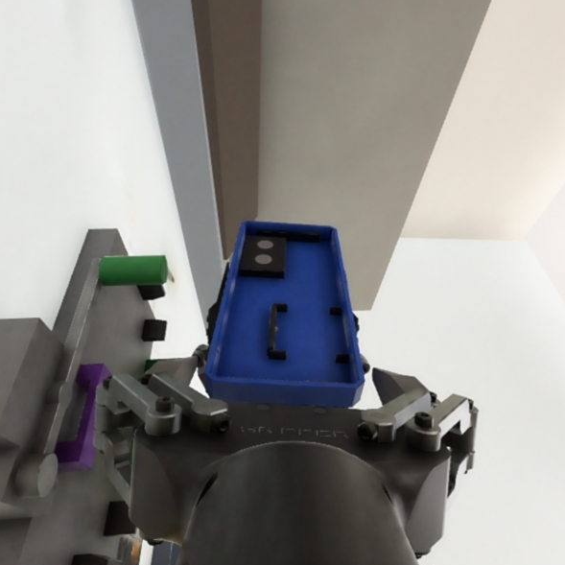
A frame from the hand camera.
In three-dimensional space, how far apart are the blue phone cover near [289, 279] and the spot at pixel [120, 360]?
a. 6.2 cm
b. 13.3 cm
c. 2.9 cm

b

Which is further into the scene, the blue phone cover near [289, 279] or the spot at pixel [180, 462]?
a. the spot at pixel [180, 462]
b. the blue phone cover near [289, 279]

b

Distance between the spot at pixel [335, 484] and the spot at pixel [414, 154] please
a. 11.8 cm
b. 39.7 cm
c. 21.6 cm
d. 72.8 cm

d

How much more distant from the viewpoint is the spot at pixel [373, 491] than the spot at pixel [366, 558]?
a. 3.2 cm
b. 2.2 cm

b

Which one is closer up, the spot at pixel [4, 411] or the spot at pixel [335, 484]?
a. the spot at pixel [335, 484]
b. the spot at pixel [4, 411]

a

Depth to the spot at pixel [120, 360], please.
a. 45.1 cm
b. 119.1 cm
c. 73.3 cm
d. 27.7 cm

d

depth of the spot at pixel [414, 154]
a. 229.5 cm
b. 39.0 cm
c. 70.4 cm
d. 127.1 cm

c

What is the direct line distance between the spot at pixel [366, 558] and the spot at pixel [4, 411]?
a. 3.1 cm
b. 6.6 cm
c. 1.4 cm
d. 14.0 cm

d

